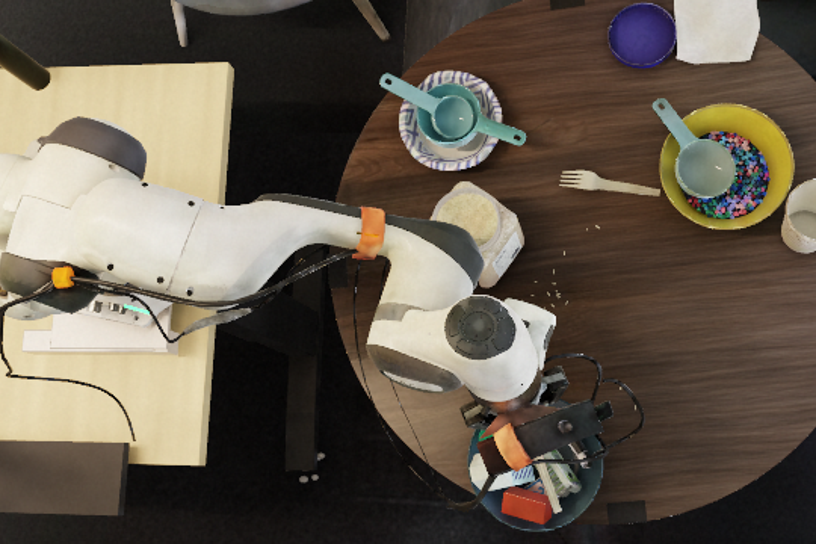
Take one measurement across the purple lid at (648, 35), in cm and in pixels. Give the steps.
Real size ≈ 9.9 cm
Edge pixels: (607, 35), (676, 35)
Size in the image = 676 − 607 = 69 px
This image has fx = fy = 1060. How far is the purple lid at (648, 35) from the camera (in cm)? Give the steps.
Depth = focal length × real size / size in the image = 1060 × 9.9 / 69 = 152.1 cm
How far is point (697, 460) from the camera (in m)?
1.42
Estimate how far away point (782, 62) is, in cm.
150.7
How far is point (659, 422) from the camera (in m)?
1.43
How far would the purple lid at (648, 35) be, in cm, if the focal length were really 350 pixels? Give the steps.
Depth = focal length × real size / size in the image = 350 × 9.9 / 69 = 50.2 cm
